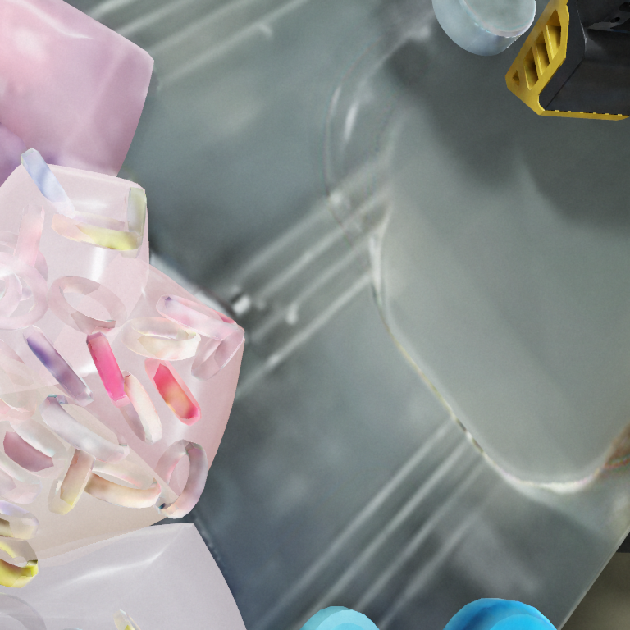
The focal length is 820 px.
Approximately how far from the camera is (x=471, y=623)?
16.3 centimetres

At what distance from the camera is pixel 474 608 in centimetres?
16.8

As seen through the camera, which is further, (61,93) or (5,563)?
(61,93)

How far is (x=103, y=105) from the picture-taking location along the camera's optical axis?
21.7 centimetres

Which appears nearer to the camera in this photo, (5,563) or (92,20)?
(5,563)

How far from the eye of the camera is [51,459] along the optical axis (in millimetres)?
185

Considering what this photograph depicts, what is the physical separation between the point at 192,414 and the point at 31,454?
0.039 metres

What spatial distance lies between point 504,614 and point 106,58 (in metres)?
0.168

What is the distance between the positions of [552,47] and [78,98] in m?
0.137

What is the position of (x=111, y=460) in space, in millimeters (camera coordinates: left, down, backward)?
(48, 34, -192)

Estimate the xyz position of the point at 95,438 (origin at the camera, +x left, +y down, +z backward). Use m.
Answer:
(0.050, 0.028, -0.187)

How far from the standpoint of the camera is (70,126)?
0.693 feet

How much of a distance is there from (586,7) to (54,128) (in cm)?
14.1

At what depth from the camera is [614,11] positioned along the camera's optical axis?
0.208m

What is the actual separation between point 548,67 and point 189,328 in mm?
133

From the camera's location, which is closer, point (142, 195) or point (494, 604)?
point (494, 604)

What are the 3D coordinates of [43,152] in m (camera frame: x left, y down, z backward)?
(0.070, -0.042, -0.211)

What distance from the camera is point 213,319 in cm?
20.8

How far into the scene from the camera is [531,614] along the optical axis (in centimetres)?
16.6

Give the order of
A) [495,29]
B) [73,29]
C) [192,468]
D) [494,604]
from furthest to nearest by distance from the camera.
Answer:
[495,29]
[73,29]
[192,468]
[494,604]

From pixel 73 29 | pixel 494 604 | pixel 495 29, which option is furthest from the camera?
pixel 495 29

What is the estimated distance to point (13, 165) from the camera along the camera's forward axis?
0.207 m

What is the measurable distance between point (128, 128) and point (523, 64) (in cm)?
13.0
